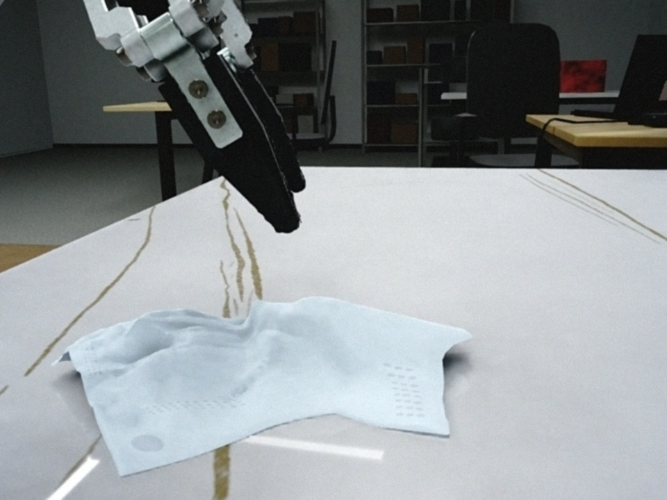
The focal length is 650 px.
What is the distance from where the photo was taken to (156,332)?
267 millimetres

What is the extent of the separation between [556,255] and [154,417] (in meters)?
0.313

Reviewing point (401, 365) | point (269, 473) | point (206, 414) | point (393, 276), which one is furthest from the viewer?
point (393, 276)

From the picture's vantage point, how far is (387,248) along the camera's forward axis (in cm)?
47.5

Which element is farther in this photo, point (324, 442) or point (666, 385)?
point (666, 385)

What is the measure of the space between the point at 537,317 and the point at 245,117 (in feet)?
0.679

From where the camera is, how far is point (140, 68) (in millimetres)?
194

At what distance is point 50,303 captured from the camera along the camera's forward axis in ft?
1.206

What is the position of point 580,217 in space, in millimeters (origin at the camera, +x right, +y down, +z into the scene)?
(213, -29, 567)

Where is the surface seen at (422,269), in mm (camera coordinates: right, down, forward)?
(57, 13, 421)

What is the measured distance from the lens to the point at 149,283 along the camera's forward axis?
40.1cm

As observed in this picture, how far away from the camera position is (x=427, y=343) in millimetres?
267

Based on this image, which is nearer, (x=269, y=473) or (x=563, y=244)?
(x=269, y=473)

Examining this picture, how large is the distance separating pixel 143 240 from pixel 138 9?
316 millimetres

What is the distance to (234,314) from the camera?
34.7cm

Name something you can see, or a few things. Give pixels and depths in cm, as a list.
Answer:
- pale blue crumpled tissue (317, 346): 26.3 cm

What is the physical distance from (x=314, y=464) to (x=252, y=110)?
0.374 ft

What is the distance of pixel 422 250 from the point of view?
468 millimetres
